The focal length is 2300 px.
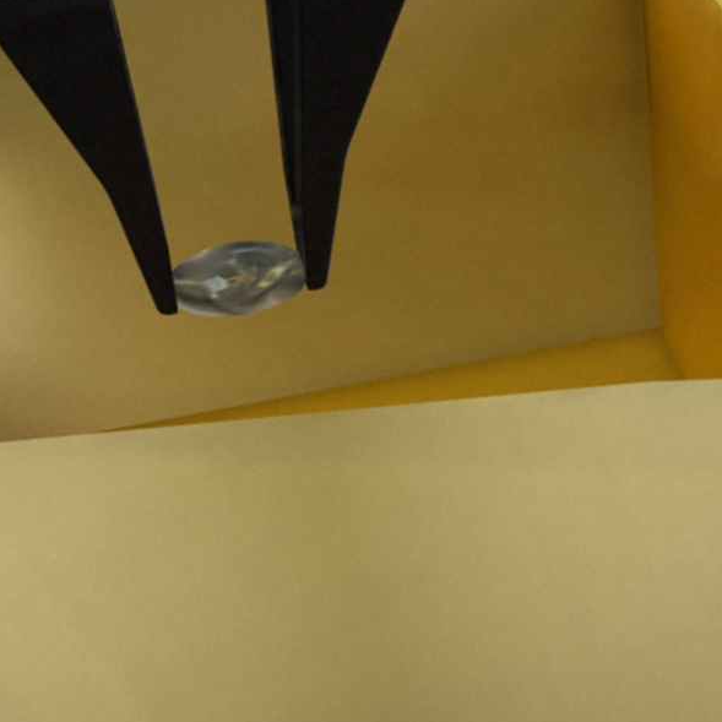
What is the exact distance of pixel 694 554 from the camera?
0.34 m

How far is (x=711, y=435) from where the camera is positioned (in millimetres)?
347

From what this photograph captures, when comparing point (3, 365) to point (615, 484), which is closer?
point (615, 484)

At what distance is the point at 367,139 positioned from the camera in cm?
58.8

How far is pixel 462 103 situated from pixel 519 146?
0.065 ft

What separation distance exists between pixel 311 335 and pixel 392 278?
0.086ft

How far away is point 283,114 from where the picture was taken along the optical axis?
421 millimetres

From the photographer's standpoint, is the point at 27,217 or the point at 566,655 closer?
the point at 566,655

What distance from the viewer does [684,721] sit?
32.4cm

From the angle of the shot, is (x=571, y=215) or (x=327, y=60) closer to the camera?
(x=327, y=60)

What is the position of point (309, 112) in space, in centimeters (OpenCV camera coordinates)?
(-0.9, -4.2, 38.8)

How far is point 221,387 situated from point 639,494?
0.28 meters

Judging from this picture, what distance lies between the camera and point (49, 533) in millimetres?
346

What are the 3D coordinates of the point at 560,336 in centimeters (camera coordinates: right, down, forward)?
(5.4, -0.7, 62.3)

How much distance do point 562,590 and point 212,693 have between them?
0.173ft

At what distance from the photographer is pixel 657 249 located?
0.61 metres

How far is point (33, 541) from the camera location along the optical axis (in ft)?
1.14
